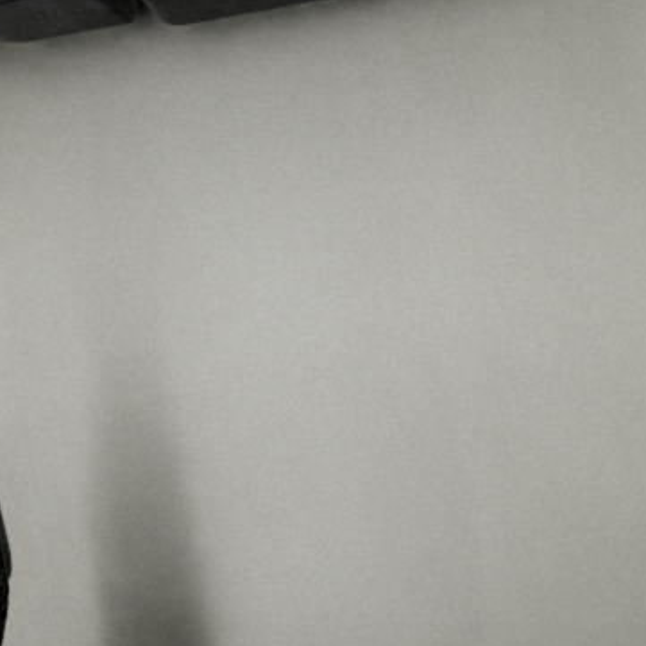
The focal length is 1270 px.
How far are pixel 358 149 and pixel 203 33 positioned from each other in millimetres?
25

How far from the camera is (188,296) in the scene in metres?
0.167

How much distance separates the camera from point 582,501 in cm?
16.1

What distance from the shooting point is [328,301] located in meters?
0.165

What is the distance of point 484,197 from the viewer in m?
0.163

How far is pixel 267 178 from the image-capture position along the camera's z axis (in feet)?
0.545

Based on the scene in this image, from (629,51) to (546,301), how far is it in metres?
0.033

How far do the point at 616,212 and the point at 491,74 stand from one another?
0.024 meters

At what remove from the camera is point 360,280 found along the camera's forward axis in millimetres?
165

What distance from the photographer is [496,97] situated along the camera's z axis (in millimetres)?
163

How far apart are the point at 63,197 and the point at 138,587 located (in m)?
0.053

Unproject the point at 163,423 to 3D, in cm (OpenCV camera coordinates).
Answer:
(-2.1, 1.3, 16.7)

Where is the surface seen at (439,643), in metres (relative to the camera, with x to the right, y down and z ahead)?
(0.015, 0.042, 0.163)

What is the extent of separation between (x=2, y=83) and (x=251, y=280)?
42 mm

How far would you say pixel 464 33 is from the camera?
16.3 centimetres

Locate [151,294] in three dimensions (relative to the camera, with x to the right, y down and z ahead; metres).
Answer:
(-0.023, -0.004, 0.168)

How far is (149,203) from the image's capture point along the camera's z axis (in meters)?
0.168
